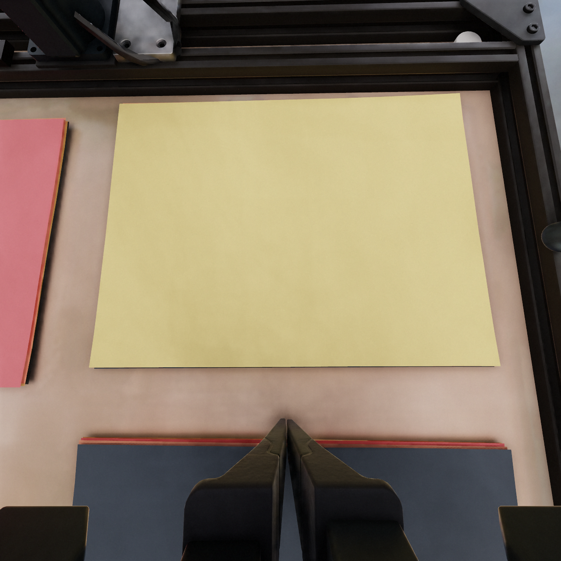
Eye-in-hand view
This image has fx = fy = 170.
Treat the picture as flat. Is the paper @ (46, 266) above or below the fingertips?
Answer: above
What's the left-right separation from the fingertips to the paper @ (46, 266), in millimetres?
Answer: left 200 mm
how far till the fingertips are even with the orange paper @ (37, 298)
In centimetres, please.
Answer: about 0.7 cm
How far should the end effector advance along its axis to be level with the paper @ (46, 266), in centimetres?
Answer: about 1.0 cm
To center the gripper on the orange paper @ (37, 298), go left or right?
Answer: left
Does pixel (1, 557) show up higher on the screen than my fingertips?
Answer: no
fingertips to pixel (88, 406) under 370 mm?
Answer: yes
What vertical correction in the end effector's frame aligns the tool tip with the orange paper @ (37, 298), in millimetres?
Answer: up 90 mm
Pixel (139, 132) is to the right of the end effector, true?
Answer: no
